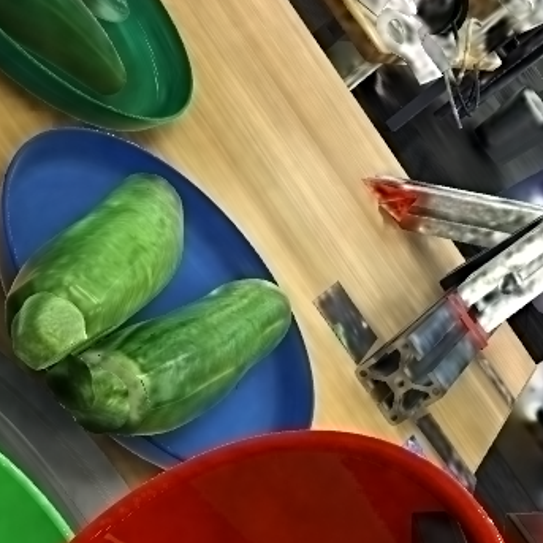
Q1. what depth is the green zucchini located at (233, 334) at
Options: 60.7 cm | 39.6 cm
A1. 39.6 cm

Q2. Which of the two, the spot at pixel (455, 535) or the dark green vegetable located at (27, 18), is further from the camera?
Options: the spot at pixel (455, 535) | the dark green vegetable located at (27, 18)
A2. the dark green vegetable located at (27, 18)

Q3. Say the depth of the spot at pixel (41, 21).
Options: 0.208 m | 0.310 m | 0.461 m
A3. 0.461 m

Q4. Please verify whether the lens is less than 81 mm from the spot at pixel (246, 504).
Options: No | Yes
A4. No

